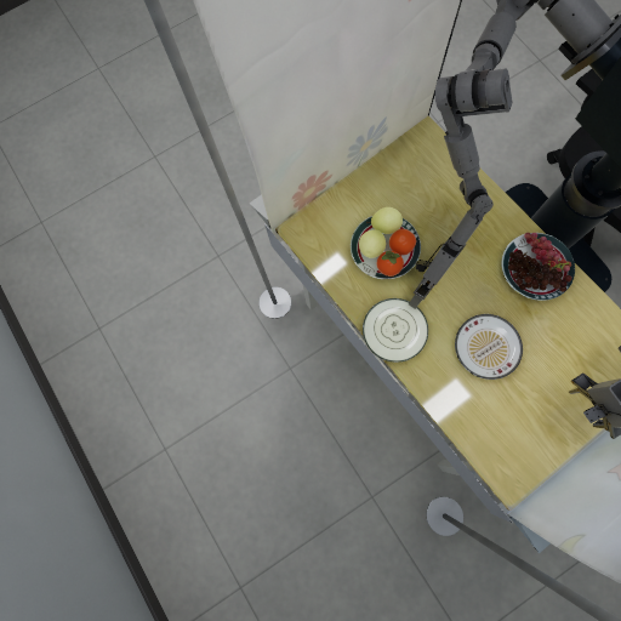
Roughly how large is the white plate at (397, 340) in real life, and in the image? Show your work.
Actual size ≈ 17.7 cm
Edge pixels: (362, 330), (428, 330)
Size in the image = 428 − 362 = 66 px
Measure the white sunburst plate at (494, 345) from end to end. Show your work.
Actual size ≈ 17.9 cm
Edge pixels: (455, 346), (522, 346)
Size in the image = 522 − 455 = 67 px
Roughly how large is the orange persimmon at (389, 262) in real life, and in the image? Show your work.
Actual size ≈ 6.9 cm
Edge pixels: (380, 272), (398, 254)
Size in the image = √((398 − 380)² + (272 − 254)²) = 25 px
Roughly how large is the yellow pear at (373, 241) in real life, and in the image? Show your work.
Actual size ≈ 7.4 cm
Edge pixels: (362, 253), (381, 234)
Size in the image = √((381 − 362)² + (253 − 234)²) = 27 px
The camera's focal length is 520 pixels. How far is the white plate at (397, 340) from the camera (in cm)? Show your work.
Distance = focal length × actual size / size in the image = 520 × 17.7 / 66 = 139.5 cm
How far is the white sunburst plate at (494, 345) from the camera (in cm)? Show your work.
Distance = focal length × actual size / size in the image = 520 × 17.9 / 67 = 138.9 cm
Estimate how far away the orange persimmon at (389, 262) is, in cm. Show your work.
Distance = focal length × actual size / size in the image = 520 × 6.9 / 25 = 143.5 cm
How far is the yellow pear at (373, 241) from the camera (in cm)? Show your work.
Distance = focal length × actual size / size in the image = 520 × 7.4 / 27 = 142.5 cm
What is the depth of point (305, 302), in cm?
222.1
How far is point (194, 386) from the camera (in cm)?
215.0
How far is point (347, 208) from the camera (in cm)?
152.0
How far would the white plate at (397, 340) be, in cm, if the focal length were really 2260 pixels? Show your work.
Distance = focal length × actual size / size in the image = 2260 × 17.7 / 66 = 606.1 cm
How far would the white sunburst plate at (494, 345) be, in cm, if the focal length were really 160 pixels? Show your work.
Distance = focal length × actual size / size in the image = 160 × 17.9 / 67 = 42.7 cm
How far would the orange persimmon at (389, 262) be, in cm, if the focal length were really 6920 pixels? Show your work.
Distance = focal length × actual size / size in the image = 6920 × 6.9 / 25 = 1909.9 cm
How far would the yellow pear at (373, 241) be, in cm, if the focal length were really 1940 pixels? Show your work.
Distance = focal length × actual size / size in the image = 1940 × 7.4 / 27 = 531.7 cm
